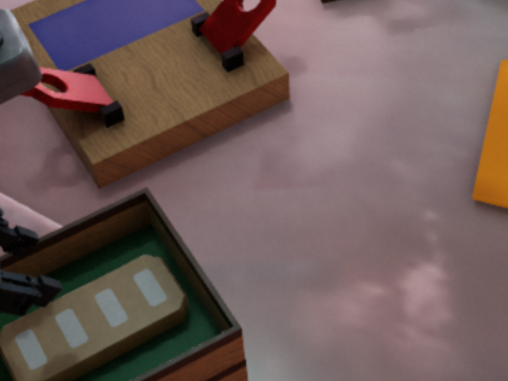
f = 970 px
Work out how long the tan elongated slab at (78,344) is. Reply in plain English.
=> Measured along its longest side, the tan elongated slab at (78,344) is about 12.7 centimeters.
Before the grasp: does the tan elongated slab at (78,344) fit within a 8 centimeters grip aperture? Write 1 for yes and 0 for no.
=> 1
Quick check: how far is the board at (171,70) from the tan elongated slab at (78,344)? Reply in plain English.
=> The distance from the board at (171,70) to the tan elongated slab at (78,344) is 33.4 centimeters.
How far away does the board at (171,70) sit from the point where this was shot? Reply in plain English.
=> Relative to the camera, the board at (171,70) sits at a depth of 90.3 centimeters.
